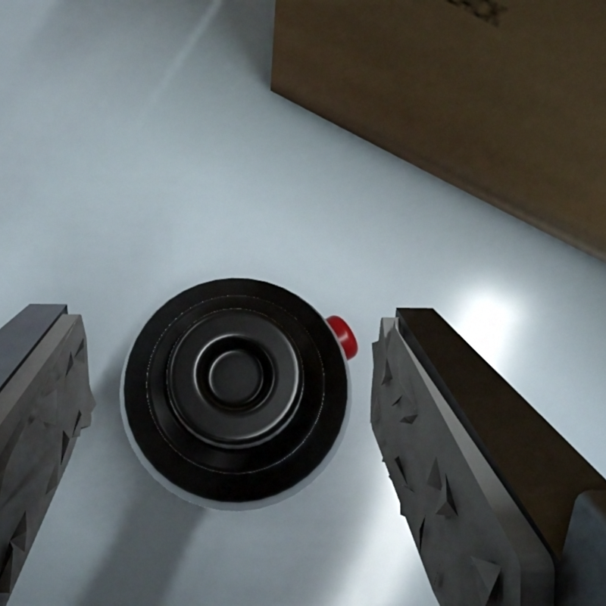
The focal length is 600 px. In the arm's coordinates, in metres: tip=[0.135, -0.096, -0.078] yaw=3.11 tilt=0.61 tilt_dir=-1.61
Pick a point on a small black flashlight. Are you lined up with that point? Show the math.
Small black flashlight: pixel (251, 370)
Going straight down, the gripper lands at: (233, 383)
Error right in the image ≈ 0.003 m
Error up in the image ≈ 0.002 m
Image right, in the arm's axes = (cos(yaw), sin(yaw)) = (cos(3.11), sin(3.11)) = (-1.000, 0.032)
Image up, in the arm's axes = (-sin(yaw), cos(yaw)) = (-0.032, -1.000)
Move = error right × image right + error up × image up = 0.003 × (-1.000, 0.032) + 0.002 × (-0.032, -1.000) = (-0.003, -0.002) m
New position = tip + move = (0.135, -0.096) + (-0.003, -0.002) = (0.132, -0.098) m
Distance to move = √((-0.003)² + (-0.002)²) = 0.004 m
Lined up (within 0.02 m)? 0.004 < 0.02, so yes
